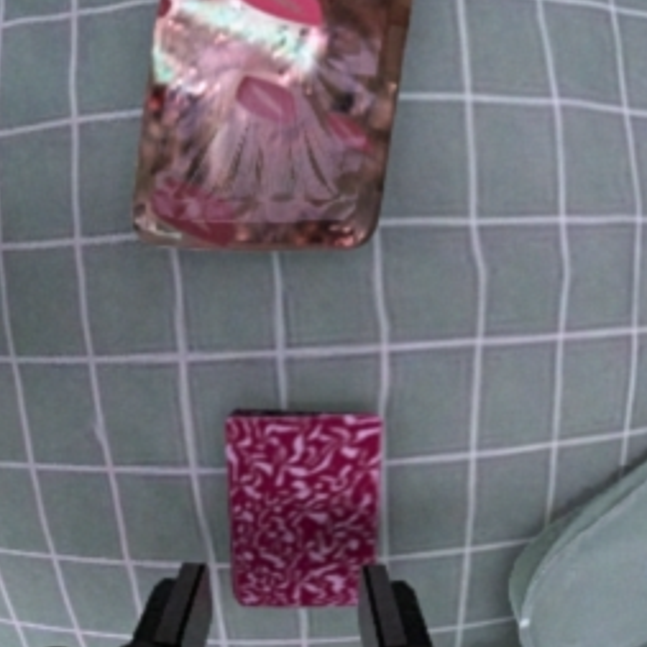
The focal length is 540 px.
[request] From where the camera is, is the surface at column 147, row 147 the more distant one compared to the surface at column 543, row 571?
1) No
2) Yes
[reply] 1)
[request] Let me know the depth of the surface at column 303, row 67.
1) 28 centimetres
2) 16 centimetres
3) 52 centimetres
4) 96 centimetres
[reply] 2)
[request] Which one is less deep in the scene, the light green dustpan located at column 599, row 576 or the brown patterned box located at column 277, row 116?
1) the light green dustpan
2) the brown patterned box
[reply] 2)
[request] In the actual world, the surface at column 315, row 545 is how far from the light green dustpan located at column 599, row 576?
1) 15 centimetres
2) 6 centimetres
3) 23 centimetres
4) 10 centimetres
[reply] 1)
